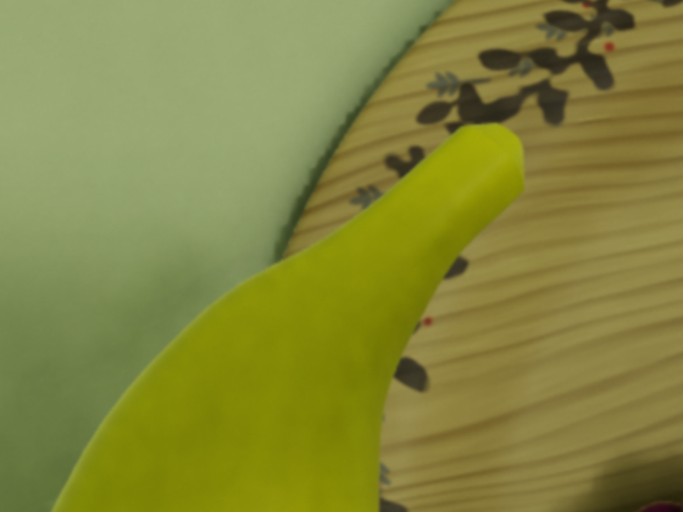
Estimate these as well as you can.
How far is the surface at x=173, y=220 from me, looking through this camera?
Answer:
around 28.4 cm
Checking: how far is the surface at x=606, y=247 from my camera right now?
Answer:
around 28.3 cm
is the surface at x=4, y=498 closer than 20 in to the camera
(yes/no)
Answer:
yes
